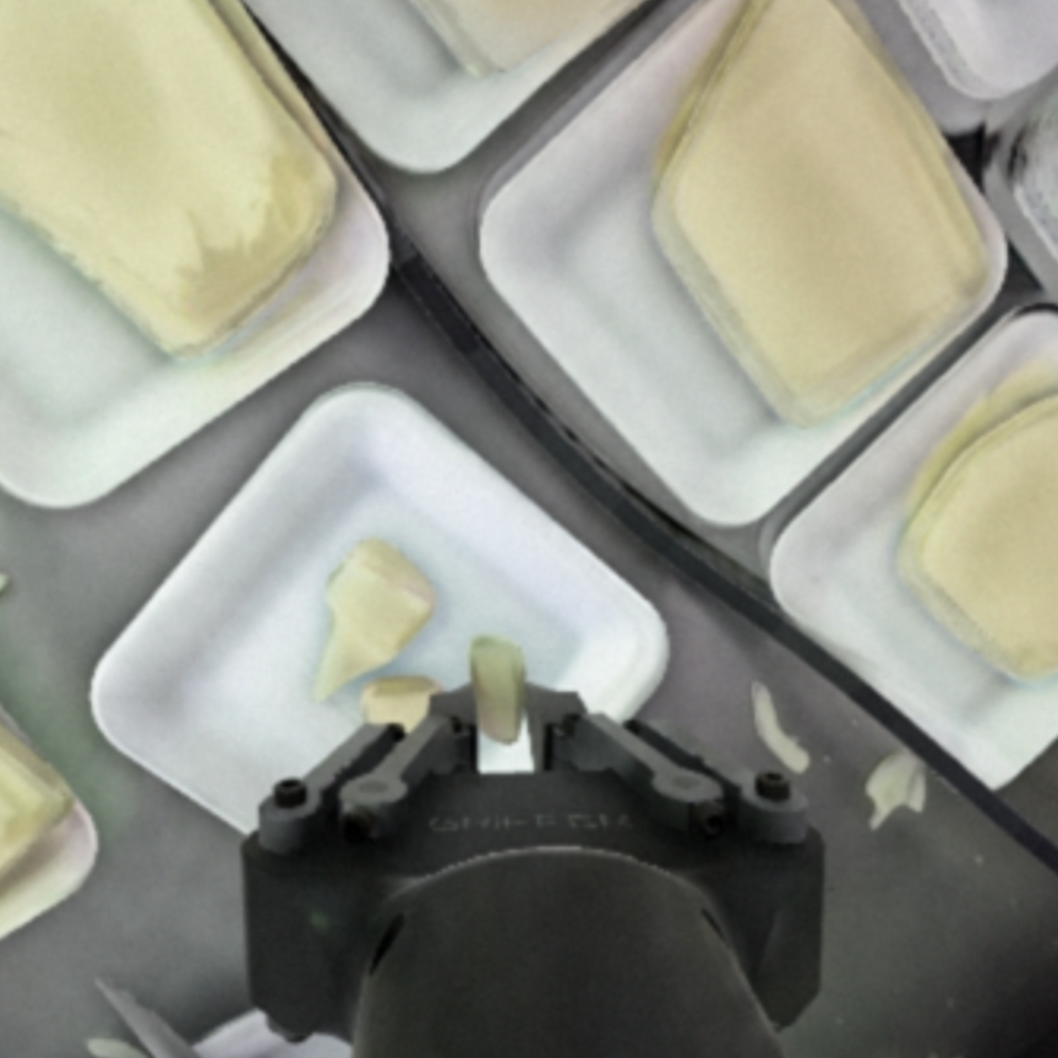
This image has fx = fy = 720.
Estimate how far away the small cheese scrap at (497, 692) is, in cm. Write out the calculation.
Actual span ~ 3.5 cm
Opposite edges: (497, 635), (497, 742)
Span in the image = 742 - 635 = 107 px
Distance = focal length * actual span / span in the image = 720 * 3.5 / 107 = 23.6 cm
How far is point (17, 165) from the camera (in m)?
0.205
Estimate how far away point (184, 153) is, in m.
0.205
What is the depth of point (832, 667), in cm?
25.2
